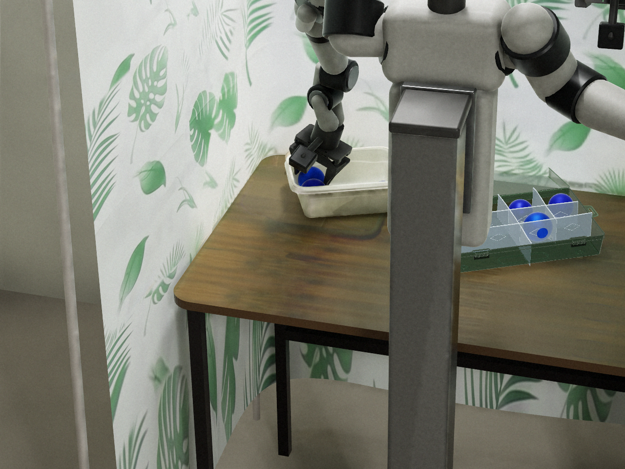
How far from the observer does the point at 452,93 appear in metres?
2.52

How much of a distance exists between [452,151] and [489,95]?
0.16 m

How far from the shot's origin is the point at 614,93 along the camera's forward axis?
2.52m

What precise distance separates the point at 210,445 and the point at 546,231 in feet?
2.52

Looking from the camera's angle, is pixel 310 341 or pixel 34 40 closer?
pixel 310 341

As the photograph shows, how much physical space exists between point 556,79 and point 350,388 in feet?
5.14

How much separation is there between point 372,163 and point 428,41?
78.0 cm

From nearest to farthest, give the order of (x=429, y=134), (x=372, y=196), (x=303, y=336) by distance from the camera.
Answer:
(x=429, y=134), (x=372, y=196), (x=303, y=336)

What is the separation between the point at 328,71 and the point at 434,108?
59.1 centimetres

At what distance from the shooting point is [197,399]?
3043 millimetres

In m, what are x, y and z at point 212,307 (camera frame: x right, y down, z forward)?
(-0.180, 0.131, 2.893)

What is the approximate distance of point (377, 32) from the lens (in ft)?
8.34

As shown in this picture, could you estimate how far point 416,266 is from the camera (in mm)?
2554

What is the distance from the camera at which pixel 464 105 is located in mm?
2480

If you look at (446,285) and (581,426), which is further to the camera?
(581,426)

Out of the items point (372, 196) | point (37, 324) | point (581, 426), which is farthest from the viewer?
point (37, 324)

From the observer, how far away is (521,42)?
7.980 ft

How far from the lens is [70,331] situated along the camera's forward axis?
269.1 centimetres

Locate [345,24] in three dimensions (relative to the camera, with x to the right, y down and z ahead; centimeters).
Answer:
(5.3, -33.2, 252.7)

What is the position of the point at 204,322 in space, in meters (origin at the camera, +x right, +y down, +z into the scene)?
(-0.201, 0.163, 2.972)

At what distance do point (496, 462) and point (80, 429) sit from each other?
1.23 m

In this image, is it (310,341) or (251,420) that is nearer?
(310,341)

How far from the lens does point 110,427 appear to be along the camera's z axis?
3.82m
